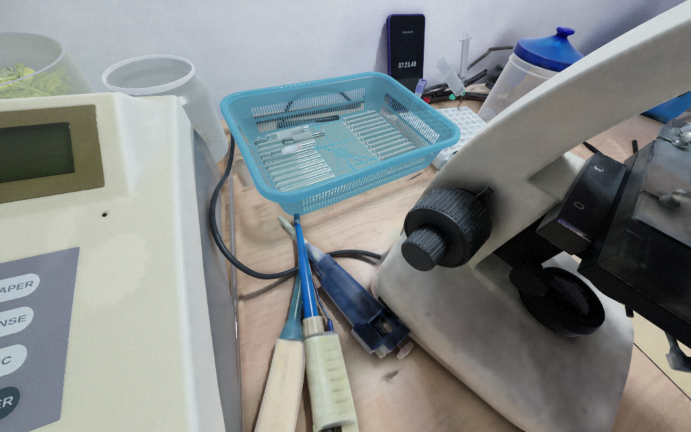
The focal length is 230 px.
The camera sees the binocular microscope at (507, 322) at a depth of 19.5 centimetres.
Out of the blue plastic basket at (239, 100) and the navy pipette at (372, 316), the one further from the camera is the blue plastic basket.
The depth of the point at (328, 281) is 24.0 centimetres.
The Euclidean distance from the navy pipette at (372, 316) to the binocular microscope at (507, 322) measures 11.6 centimetres.
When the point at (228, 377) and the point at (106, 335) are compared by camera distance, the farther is the point at (228, 377).
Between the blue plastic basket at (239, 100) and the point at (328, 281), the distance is 30.2 centimetres.
